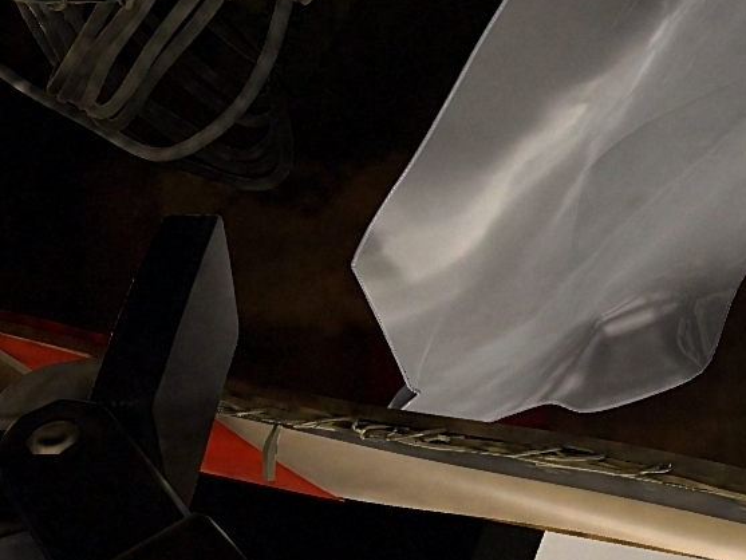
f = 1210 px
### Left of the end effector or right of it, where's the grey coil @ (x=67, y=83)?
Left

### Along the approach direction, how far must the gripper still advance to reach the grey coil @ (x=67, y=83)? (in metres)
~0.107 m

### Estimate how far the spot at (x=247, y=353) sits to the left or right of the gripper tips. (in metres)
Left 0.080 m

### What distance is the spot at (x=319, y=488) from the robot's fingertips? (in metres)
~0.133 m

